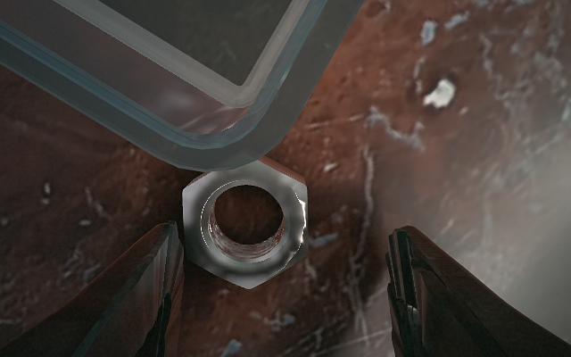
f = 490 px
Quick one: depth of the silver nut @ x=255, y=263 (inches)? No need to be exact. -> The camera is 4 inches from the silver nut @ x=255, y=263.
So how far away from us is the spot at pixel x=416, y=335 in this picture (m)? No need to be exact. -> 0.09 meters or so.
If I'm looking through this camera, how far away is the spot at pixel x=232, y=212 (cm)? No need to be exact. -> The depth is 11 centimeters.
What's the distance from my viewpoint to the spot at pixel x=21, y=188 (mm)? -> 104 millimeters.
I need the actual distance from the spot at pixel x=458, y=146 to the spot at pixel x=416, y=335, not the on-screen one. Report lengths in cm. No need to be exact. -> Around 4 centimeters.
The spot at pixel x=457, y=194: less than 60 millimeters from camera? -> no
